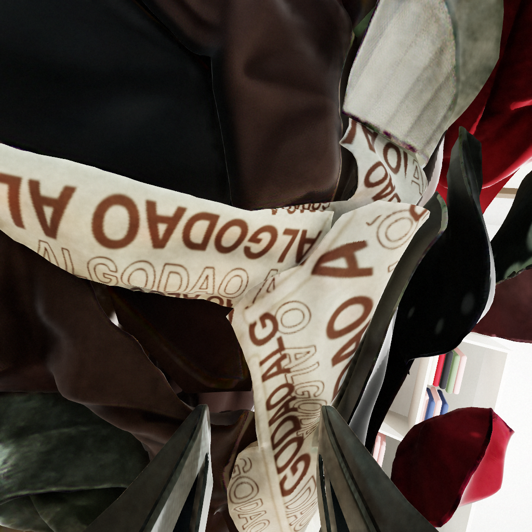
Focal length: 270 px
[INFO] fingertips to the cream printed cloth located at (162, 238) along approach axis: 1.7 cm
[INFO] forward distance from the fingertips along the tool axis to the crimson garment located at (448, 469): 0.6 cm
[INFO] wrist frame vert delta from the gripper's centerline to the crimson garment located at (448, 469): Down: 3.1 cm
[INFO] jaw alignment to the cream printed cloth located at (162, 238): Left: 3.0 cm and up: 5.5 cm
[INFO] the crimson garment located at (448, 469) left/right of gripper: Right
